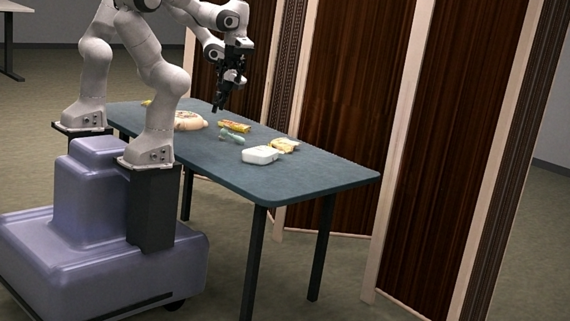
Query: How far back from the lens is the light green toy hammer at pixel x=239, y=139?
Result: about 9.2 feet
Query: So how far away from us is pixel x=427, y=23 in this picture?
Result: about 8.5 feet
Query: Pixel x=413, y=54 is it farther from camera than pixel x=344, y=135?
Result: no
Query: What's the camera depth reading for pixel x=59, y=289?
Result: about 7.1 feet
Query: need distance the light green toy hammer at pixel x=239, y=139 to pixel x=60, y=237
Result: about 2.9 feet
